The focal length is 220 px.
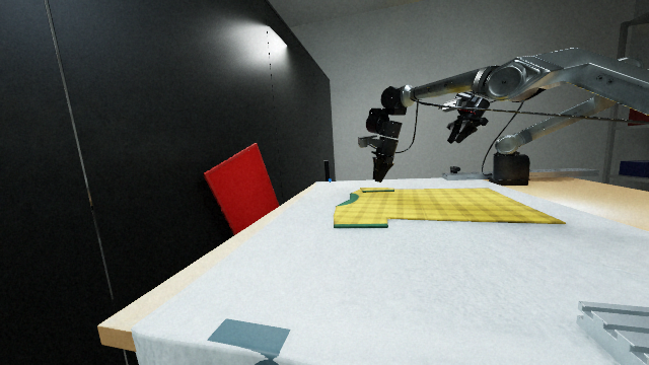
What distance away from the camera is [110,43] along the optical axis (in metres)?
0.514

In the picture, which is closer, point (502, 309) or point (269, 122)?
point (502, 309)

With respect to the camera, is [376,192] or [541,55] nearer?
[541,55]

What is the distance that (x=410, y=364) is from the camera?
15.7 cm

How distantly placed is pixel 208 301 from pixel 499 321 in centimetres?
27.6

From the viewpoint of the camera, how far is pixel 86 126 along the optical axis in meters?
0.470

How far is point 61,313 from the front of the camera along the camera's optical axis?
425mm

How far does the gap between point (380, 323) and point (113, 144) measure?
0.658 m

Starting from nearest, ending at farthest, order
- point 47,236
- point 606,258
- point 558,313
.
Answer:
point 558,313 → point 606,258 → point 47,236

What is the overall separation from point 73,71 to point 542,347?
802mm

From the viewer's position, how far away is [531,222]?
390 mm

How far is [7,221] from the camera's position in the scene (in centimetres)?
36.7

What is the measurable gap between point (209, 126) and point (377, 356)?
853 millimetres

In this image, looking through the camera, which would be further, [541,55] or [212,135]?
[212,135]

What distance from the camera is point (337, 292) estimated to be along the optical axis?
0.788 feet

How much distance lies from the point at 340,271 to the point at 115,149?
0.589 meters

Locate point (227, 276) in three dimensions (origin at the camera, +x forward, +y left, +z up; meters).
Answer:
(0.287, 0.124, -0.120)

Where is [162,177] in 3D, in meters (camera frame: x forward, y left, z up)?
(0.630, 0.455, 0.013)

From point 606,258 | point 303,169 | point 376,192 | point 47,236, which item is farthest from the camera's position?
point 303,169

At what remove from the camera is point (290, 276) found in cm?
27.7

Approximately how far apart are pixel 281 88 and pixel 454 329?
1.466 m

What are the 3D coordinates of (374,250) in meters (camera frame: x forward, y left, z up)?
(0.330, -0.074, -0.101)

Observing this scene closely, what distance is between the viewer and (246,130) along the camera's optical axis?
103.3 cm
